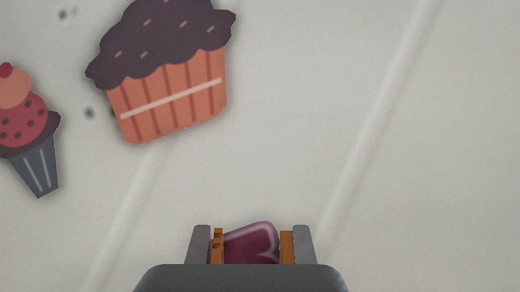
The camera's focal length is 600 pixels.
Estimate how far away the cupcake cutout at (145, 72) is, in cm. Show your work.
Physical size ~ 4.7 cm
Opposite edges: (84, 72), (225, 72)
Size in the image = 225 - 84 = 141 px
Distance = focal length * physical size / size in the image = 600 * 4.7 / 141 = 20.0 cm
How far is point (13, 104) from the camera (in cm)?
19.8
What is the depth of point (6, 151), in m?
0.196
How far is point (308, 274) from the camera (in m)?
0.065
